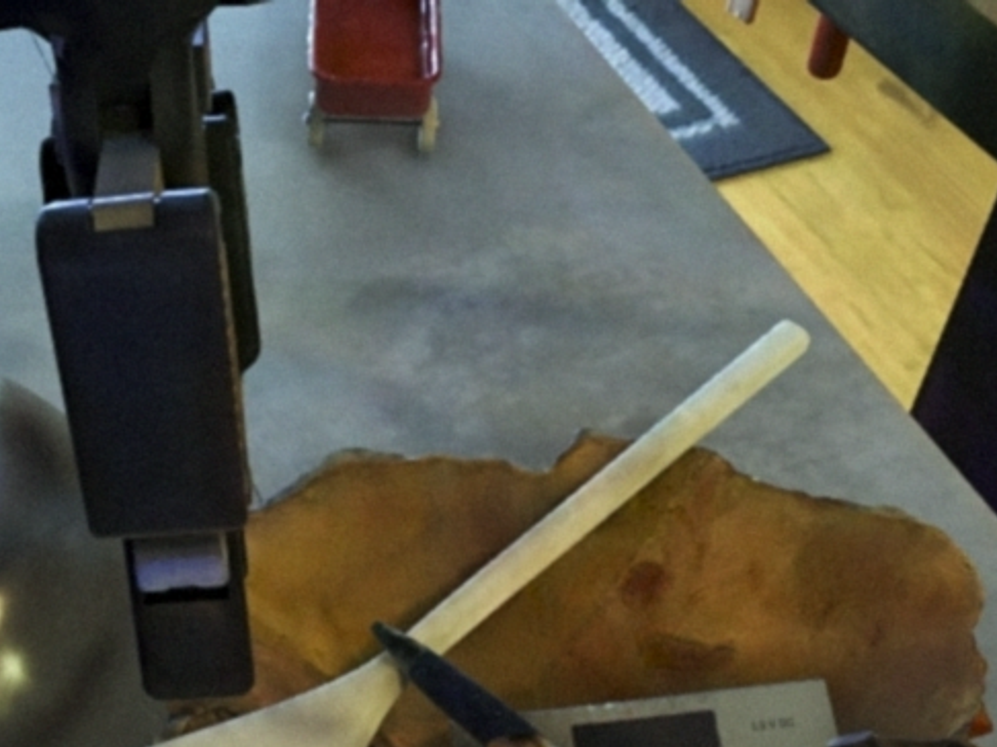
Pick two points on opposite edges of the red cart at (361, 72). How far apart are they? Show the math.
Real size ≈ 4.8 cm
Edges: (309, 71), (440, 76)
Size in the image = √((440 − 309)² + (76 − 71)²) = 131 px
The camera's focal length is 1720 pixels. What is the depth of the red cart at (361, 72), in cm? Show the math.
Depth = focal length × real size / size in the image = 1720 × 4.8 / 131 = 63.0 cm
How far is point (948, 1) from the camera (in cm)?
78.5
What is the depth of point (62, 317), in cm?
25.6
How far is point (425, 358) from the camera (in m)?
0.598
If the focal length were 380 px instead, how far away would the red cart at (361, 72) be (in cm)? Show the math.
Depth = focal length × real size / size in the image = 380 × 4.8 / 131 = 13.9 cm
